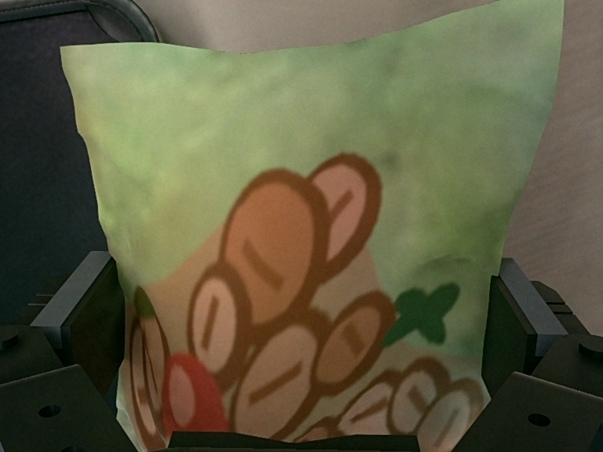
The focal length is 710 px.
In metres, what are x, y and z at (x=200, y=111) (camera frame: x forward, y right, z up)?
(0.129, -0.018, 0.021)

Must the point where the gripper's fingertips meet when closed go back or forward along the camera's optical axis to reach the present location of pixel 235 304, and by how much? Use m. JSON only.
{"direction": "back", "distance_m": 0.030}

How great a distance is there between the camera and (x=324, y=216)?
0.130 meters

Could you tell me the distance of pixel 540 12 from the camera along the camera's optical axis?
12.1 cm

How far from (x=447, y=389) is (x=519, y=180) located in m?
0.044

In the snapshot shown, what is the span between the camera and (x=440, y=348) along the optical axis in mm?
140

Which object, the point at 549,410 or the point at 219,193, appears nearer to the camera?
the point at 549,410

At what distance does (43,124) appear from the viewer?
0.239 metres

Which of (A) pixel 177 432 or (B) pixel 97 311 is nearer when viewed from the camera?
(A) pixel 177 432

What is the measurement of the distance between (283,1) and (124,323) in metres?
0.128

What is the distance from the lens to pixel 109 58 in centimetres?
13.3

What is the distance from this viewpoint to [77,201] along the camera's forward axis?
0.812 ft

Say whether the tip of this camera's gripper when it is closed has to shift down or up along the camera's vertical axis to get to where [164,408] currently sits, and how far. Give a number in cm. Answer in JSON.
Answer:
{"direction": "down", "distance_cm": 1.9}

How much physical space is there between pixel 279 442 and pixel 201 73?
2.76 inches

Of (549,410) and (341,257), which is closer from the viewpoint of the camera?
(549,410)

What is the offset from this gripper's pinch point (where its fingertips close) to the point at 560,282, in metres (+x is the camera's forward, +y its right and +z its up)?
(0.106, 0.095, -0.006)

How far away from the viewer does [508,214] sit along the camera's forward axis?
13.4 centimetres

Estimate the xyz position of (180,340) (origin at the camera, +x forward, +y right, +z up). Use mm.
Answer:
(127, -22, -20)

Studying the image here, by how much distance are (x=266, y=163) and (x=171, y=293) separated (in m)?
0.029

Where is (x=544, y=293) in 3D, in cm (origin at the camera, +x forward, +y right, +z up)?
(13.9, 4.7, -1.3)

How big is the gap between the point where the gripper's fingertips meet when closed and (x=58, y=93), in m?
0.127

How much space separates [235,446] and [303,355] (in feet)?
0.134

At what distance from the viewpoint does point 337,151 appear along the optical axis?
128 mm

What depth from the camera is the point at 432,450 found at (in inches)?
5.67

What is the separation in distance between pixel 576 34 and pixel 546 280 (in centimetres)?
8.8
